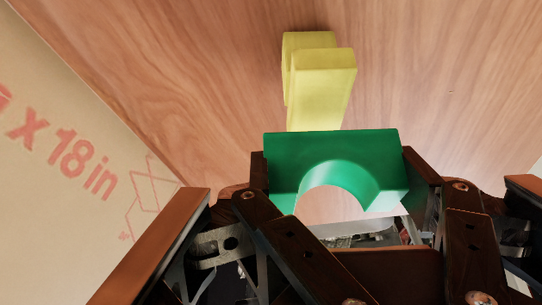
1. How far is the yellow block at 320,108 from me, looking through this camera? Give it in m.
0.183 meters.
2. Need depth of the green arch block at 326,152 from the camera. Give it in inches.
6.1 inches.
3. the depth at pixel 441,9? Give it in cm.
18.9 centimeters.
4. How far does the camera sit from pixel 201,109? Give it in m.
0.252 meters.
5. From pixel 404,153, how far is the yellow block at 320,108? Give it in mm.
48 millimeters.
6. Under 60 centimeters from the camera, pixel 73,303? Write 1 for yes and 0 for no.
1
